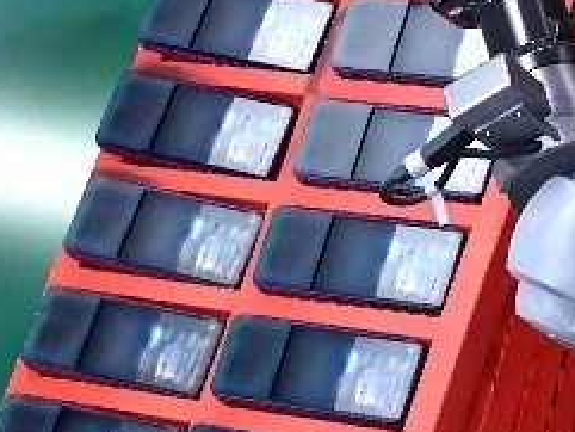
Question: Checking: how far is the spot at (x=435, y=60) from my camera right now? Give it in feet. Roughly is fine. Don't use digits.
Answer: Seven feet.

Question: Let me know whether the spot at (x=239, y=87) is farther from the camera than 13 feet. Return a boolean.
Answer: False

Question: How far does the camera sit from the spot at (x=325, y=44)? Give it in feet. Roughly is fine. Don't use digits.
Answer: Eight feet.

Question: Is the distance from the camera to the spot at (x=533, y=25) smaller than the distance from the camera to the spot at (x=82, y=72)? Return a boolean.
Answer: True

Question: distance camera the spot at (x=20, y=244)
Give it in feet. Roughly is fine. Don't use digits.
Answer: Nine feet.

